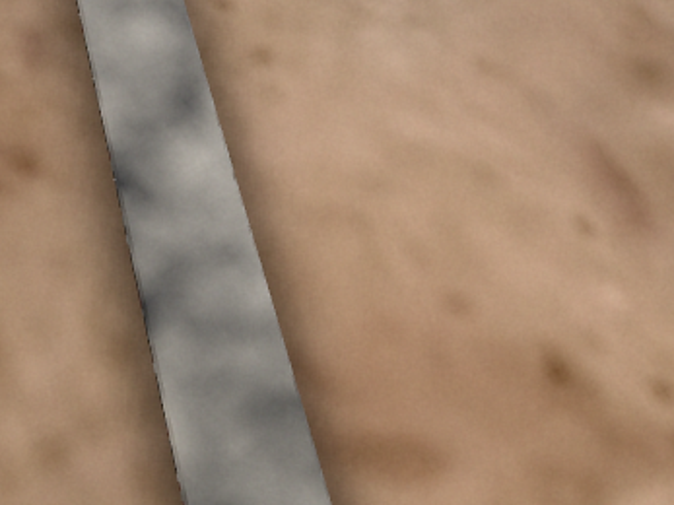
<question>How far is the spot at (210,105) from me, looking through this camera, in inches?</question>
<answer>Depth: 8.4 in.</answer>
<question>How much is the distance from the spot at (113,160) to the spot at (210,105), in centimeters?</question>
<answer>Straight line: 1.7 cm.</answer>
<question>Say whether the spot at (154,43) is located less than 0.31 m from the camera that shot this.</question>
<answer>Yes.</answer>
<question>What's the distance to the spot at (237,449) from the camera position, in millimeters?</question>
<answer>Looks like 191 mm.</answer>
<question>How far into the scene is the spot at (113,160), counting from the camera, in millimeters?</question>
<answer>About 205 mm from the camera.</answer>
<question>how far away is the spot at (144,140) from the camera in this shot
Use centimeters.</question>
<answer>Roughly 20.8 cm from the viewpoint.</answer>
